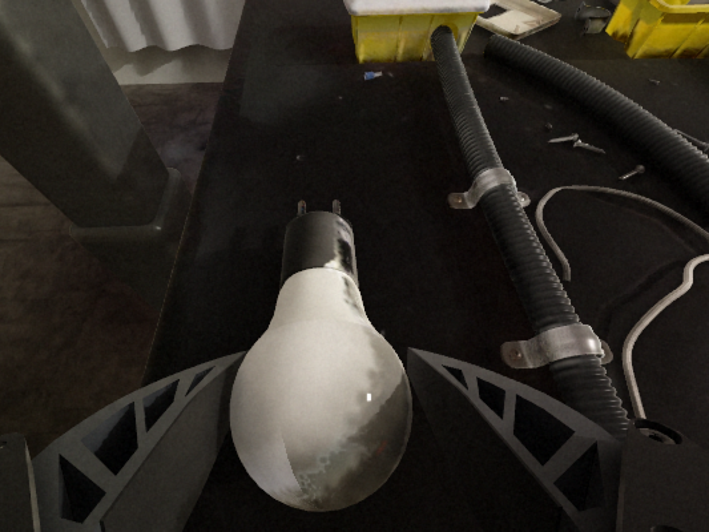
Query: As seen in the photo, which lies farther from the camera: the loose clamp @ <599, 15> or the short loose grey conduit @ <704, 185>?
Result: loose clamp
Query: As seen in the photo, which lies farther from the camera: the fixed grey conduit @ <546, 290> or the spot at <121, 99>?
Result: spot at <121, 99>
Query: As seen in the photo, which lies farther from the camera: the loose wire @ <671, 212> or the light bulb @ <290, 397>?
Result: loose wire
Query: As seen in the photo, which lies farther from the camera: the white wire @ <657, 310> or the spot at <156, 225>?
Result: spot at <156, 225>
